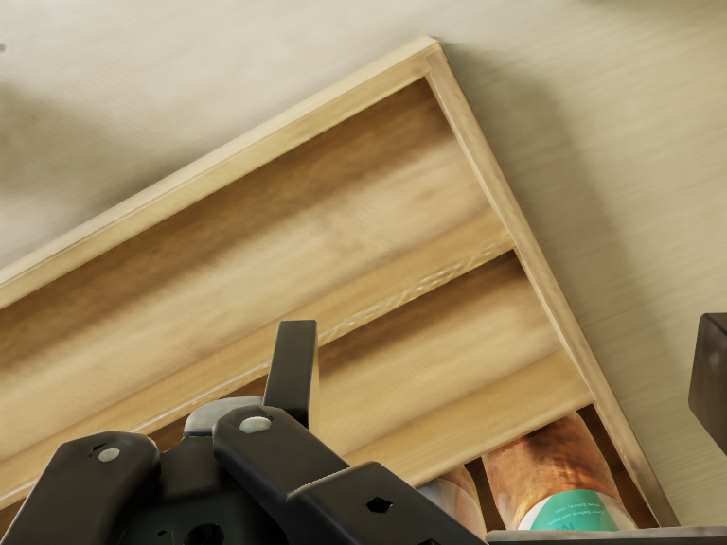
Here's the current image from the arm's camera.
Operator: Which is the more faraway one, the surface at [478, 71] or the surface at [709, 512]?
Robot: surface at [709, 512]
Operator: Depth to the surface at [489, 302], please. (Unit: centimeters)
Robot: 31.6
Operator: Now find how far the surface at [709, 512] is from the surface at [103, 37]. (Unit: centimeters)
Robot: 31.2
Operator: What's the distance between the surface at [489, 302] and the surface at [622, 158], in centimeters?
Robot: 7.3
Operator: The surface at [558, 50] is less than 50 centimeters from camera, true? Answer yes or no.
Robot: yes
Operator: camera to the surface at [622, 158] distance pls
(Unit: centimeters)
Robot: 30.8
Operator: Tell me the distance between the camera and the surface at [609, 43]. (Unit: centimeters)
Robot: 29.5
